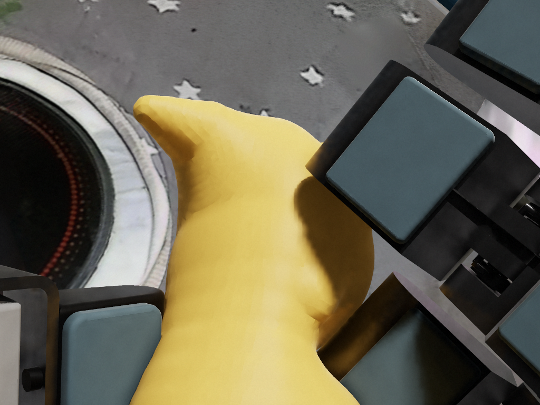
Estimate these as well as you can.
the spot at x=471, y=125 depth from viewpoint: 82 millimetres.
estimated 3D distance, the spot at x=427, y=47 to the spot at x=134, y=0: 462 millimetres.
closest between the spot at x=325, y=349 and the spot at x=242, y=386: The spot at x=242, y=386.
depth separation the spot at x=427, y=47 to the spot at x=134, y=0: 406 millimetres.
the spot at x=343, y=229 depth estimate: 105 millimetres.
